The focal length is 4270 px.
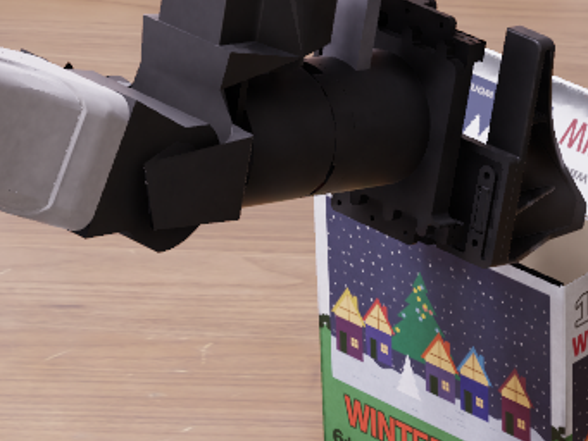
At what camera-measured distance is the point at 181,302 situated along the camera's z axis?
2.14 metres

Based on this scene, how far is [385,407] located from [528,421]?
0.308 feet

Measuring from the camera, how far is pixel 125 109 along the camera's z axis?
1.63m

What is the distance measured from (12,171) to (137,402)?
461 millimetres

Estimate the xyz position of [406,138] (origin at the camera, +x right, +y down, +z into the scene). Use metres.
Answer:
(0.046, -0.034, 1.764)

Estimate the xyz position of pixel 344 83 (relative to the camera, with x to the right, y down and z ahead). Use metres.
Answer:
(0.020, -0.056, 1.745)

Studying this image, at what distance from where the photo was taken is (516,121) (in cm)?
177.0

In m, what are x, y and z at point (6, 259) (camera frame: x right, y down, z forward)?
(-0.147, 0.020, 2.180)

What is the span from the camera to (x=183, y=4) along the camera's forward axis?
1.69 meters

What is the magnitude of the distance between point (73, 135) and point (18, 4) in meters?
0.82

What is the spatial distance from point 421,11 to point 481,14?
0.63 metres

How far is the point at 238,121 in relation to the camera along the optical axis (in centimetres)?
170.2

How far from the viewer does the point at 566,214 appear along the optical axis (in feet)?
6.04

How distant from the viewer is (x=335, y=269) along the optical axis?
6.396ft

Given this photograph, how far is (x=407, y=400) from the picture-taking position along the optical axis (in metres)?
1.95

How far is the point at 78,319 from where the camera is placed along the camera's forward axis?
2.12 m
